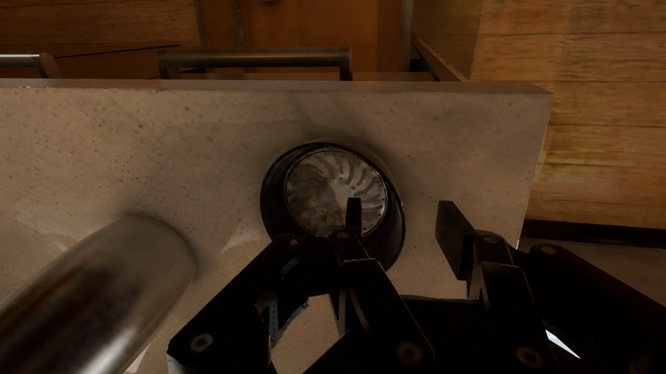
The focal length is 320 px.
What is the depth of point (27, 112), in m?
0.233
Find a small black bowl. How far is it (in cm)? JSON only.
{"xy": [279, 211], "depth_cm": 21.3}
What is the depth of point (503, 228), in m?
0.203
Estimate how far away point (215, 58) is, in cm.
26.6
